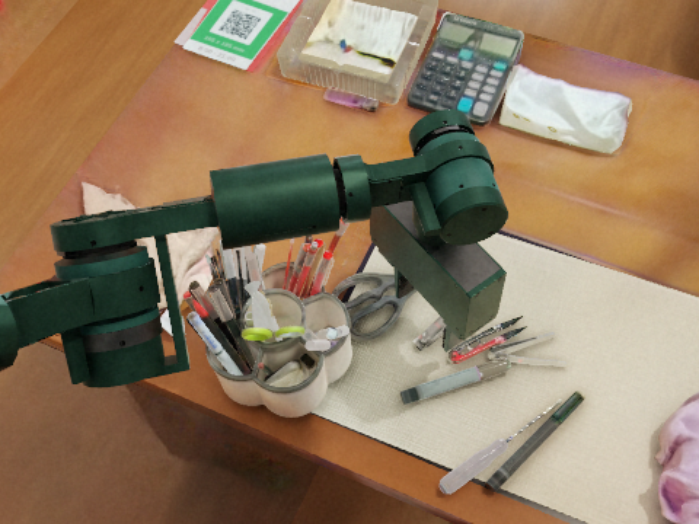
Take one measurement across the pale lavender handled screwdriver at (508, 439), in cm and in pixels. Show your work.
True size ~ 16.7 cm
Opposite edges: (441, 490), (561, 400)
Apparent size = sqrt((561 - 441)**2 + (490 - 400)**2) = 150 px
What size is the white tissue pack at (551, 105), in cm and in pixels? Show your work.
True size ~ 16.2 cm
Opposite edges: (507, 92), (626, 128)
Apparent size = sqrt((626 - 507)**2 + (128 - 92)**2) = 124 px
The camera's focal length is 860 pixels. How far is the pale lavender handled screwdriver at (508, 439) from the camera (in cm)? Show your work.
Depth = focal length * true size / apparent size = 860 * 16.7 / 150 = 95.7 cm
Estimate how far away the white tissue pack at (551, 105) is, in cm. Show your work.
Depth = focal length * true size / apparent size = 860 * 16.2 / 124 = 112.4 cm
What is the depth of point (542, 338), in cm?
97.5
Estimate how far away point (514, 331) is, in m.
0.990
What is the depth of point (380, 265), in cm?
104.8
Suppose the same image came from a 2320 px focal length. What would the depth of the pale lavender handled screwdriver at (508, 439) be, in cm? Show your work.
Depth = focal length * true size / apparent size = 2320 * 16.7 / 150 = 258.3 cm
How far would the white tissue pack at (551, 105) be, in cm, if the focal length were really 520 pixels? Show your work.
Depth = focal length * true size / apparent size = 520 * 16.2 / 124 = 67.9 cm
